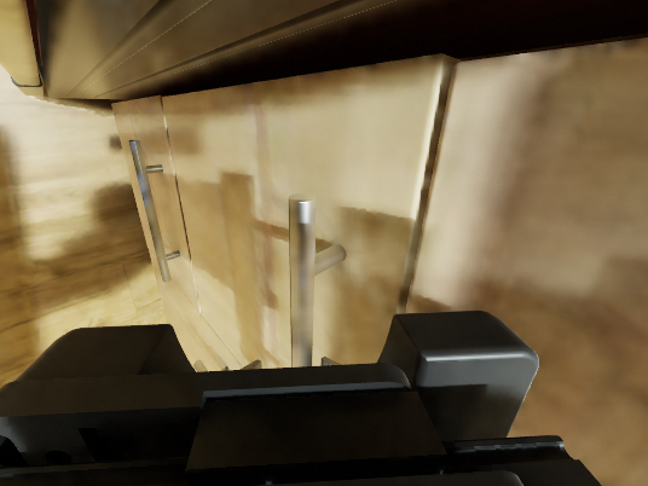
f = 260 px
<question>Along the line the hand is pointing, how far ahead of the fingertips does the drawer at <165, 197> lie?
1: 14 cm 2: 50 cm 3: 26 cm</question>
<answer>3</answer>
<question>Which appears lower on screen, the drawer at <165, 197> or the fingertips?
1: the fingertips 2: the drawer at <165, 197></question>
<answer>1</answer>
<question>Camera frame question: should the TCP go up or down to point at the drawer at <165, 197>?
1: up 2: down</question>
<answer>1</answer>
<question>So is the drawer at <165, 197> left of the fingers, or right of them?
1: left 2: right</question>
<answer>1</answer>
